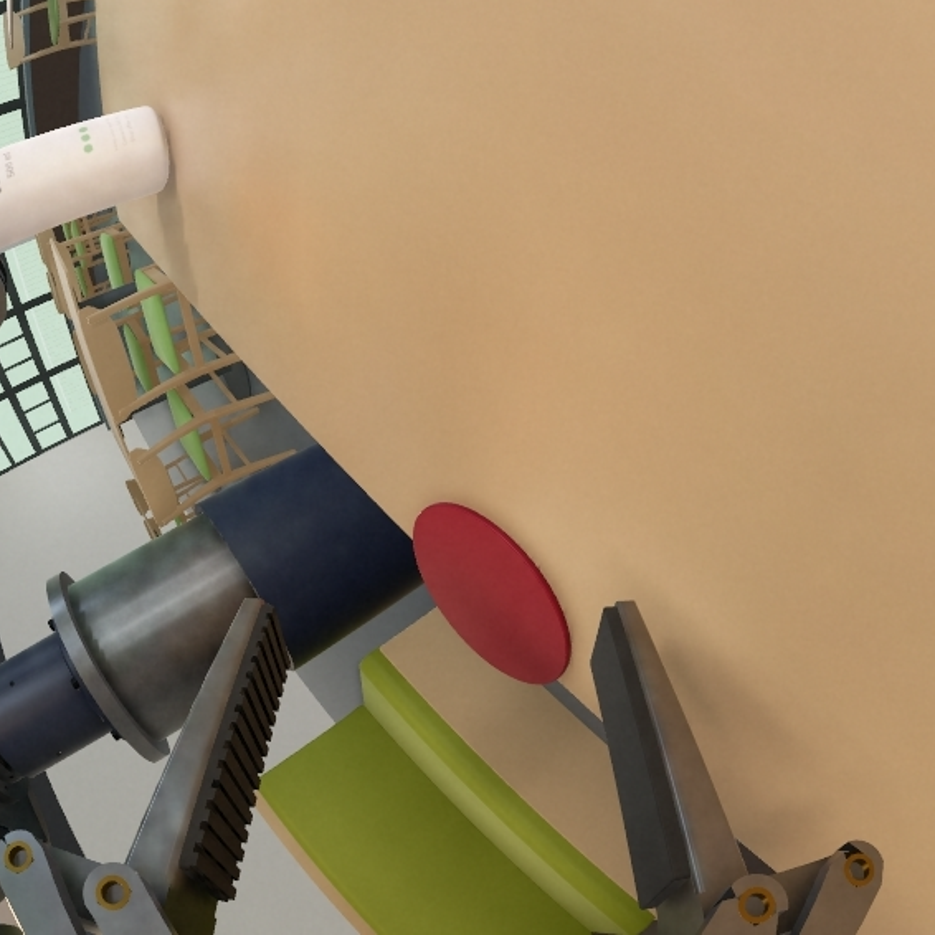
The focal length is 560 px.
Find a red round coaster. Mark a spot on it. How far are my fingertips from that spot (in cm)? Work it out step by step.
Where the fingertips would meet: at (439, 603), depth ≈ 13.2 cm
Red round coaster: at (503, 585), depth ≈ 21.1 cm
Ahead = object depth − fingertip depth = 21.1 − 13.2 = 7.9 cm
Right of the fingertips ≈ 2.3 cm
Down from the fingertips ≈ 1.4 cm
Straight-line distance = √(ahead² + right² + down²) = √(7.9² + 2.3² + 1.4²) = 8.3 cm
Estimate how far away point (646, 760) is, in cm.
8.2
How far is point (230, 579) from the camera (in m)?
0.41
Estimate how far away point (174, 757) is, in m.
0.08
